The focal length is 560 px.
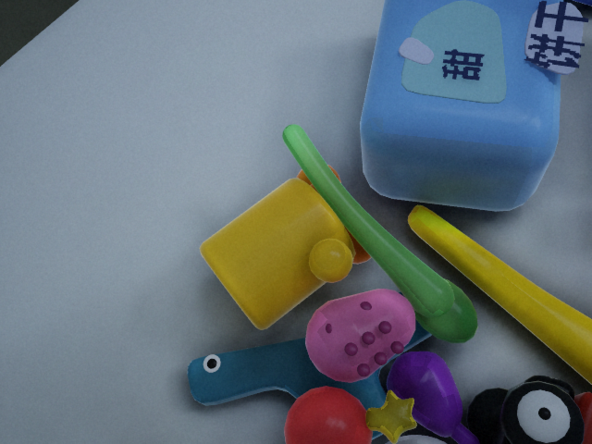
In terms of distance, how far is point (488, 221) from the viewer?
238 millimetres

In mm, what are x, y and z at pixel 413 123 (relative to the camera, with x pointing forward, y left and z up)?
(199, -41, 35)

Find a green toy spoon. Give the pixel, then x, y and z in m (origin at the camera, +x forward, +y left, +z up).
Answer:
(430, 296), at (0.197, -0.047, -0.026)

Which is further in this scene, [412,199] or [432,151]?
[412,199]

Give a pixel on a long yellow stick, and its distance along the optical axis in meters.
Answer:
[483,267], 0.216 meters

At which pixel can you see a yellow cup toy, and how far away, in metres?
[282, 226], 0.204 metres

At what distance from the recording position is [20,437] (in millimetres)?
228

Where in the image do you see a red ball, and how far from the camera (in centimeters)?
(350,420), 17.7 centimeters

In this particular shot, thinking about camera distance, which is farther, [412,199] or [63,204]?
[63,204]

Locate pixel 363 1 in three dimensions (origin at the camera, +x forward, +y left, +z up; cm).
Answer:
(30.1, -3.6, 11.8)

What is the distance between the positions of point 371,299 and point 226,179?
10.4cm

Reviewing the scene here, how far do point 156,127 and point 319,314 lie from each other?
0.476 ft

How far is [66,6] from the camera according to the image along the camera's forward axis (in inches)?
20.13

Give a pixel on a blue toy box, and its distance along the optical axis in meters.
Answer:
(463, 133), 0.195 meters

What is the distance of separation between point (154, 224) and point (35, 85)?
0.119m

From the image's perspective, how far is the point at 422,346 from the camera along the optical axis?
0.220 metres

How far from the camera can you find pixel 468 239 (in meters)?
0.223

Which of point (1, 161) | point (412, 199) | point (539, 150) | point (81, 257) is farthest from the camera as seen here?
point (1, 161)

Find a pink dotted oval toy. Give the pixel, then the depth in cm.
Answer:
[383,323], 18.6 cm

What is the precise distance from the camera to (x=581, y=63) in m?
0.265

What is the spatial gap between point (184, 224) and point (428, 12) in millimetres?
138

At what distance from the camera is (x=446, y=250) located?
0.223 meters

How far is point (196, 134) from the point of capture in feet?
0.917
